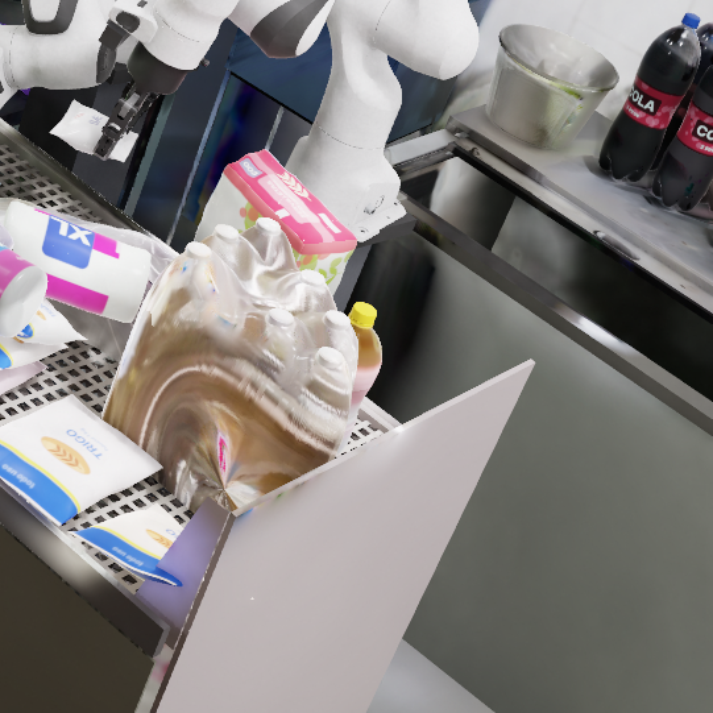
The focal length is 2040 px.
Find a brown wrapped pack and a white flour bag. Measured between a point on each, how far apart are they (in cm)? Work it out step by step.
Brown wrapped pack: at (257, 380), depth ≈ 229.8 cm
White flour bag: at (50, 469), depth ≈ 230.6 cm
Offset across the image ≈ 25.5 cm
Depth offset = 230.6 − 229.8 = 0.8 cm
Straight-line distance = √(offset across the image² + depth offset²) = √(25.5² + 0.8²) = 25.5 cm
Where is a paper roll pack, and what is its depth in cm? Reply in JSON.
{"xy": [90, 269], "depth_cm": 246.1}
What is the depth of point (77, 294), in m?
2.476
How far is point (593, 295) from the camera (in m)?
4.222
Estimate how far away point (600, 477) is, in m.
3.485
